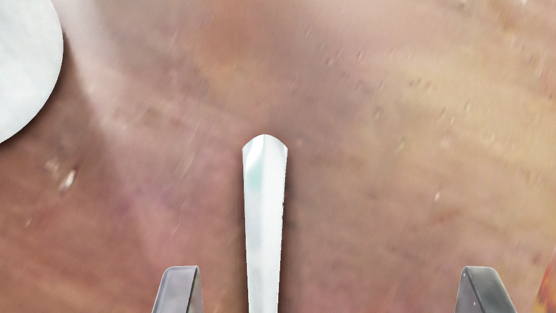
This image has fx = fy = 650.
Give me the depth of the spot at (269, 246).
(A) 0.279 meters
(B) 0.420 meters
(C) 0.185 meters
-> C
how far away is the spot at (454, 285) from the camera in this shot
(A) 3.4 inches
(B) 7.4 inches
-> B
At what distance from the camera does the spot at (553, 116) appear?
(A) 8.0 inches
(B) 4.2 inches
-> A
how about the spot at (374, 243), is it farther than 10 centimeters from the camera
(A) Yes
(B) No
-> A
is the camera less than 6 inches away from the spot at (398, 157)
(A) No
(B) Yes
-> A
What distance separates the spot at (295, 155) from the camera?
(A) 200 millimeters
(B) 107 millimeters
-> A
